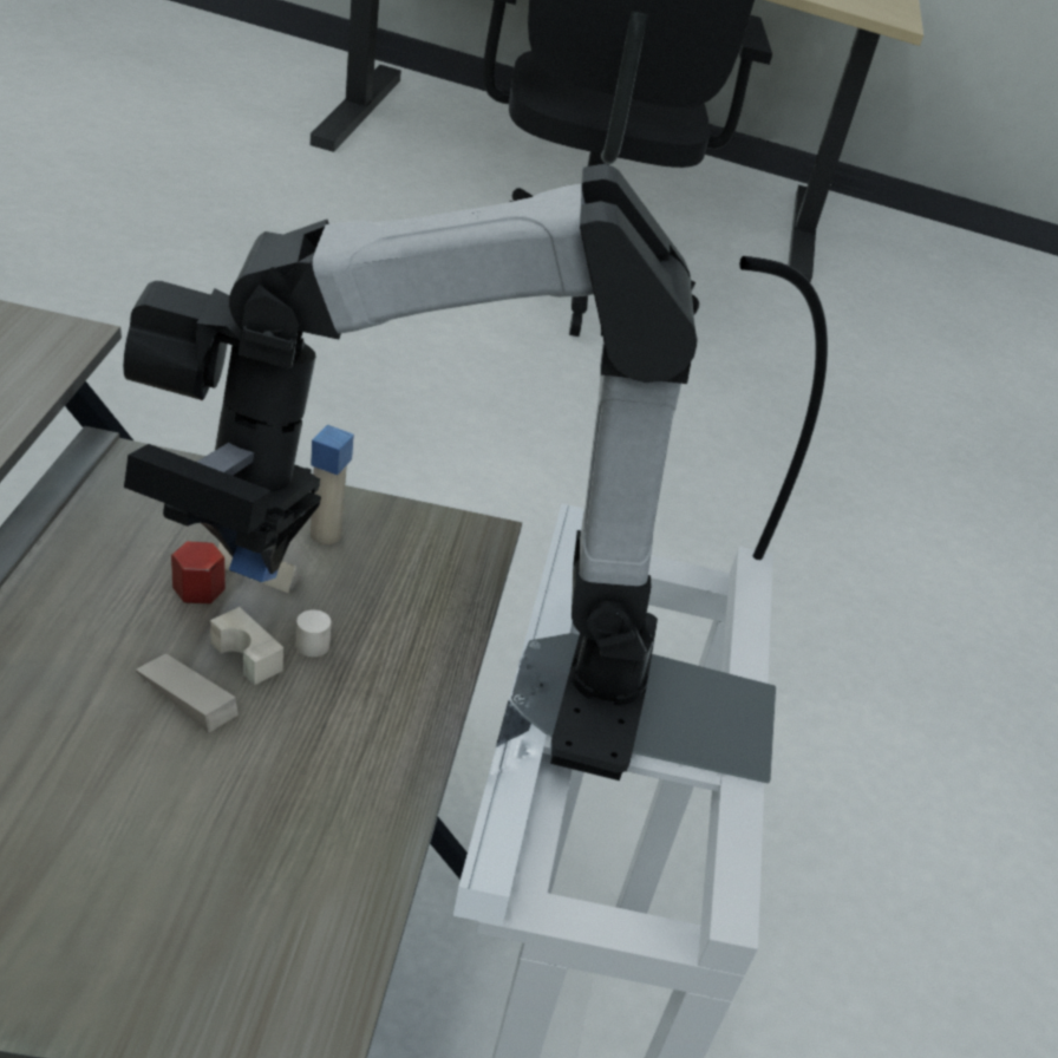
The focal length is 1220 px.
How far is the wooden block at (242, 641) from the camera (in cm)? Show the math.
Actual size ≈ 6.9 cm
Endpoints: (217, 617), (276, 674)
Size in the image = √((276 - 217)² + (674 - 617)²) = 82 px
Distance from the camera = focal length × actual size / size in the image = 1220 × 6.9 / 82 = 102.7 cm
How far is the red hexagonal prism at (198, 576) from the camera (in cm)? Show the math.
Actual size ≈ 5.4 cm
Endpoints: (198, 542), (198, 603)
Size in the image = 603 - 542 = 61 px
Distance from the camera = focal length × actual size / size in the image = 1220 × 5.4 / 61 = 108.0 cm
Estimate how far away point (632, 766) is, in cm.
107.2
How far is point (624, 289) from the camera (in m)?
0.798
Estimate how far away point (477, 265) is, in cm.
80.5
